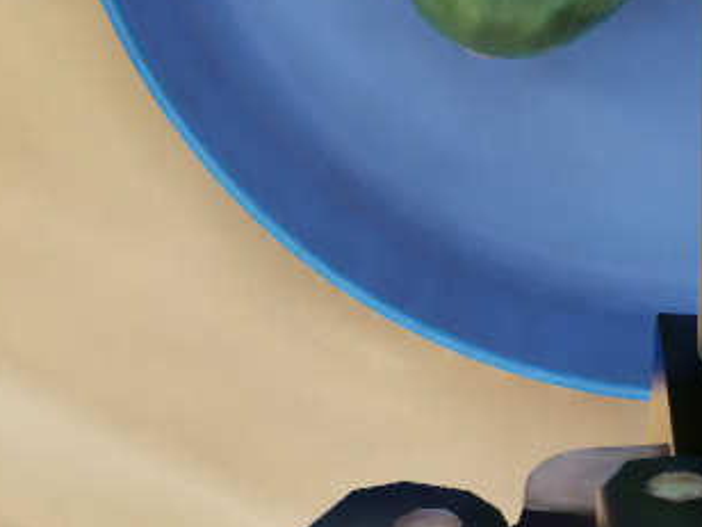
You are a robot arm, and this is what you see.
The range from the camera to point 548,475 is 14 centimeters.
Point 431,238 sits 27 centimeters from the camera.
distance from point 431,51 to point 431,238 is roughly 3 centimeters
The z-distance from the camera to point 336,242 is 26 centimeters.
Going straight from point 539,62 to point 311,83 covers 4 centimeters.
